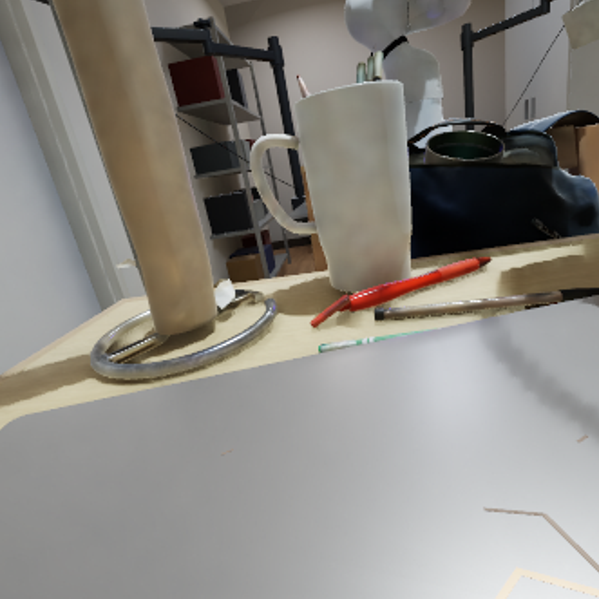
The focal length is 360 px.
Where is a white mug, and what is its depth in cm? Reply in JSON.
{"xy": [364, 192], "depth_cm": 26.4}
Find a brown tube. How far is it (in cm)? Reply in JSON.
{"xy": [172, 263], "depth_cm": 23.7}
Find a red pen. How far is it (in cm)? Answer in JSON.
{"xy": [386, 292], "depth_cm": 26.3}
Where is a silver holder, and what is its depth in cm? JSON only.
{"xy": [111, 366], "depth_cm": 22.0}
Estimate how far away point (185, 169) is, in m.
0.240
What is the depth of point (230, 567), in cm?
8.4
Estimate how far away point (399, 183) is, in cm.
27.2
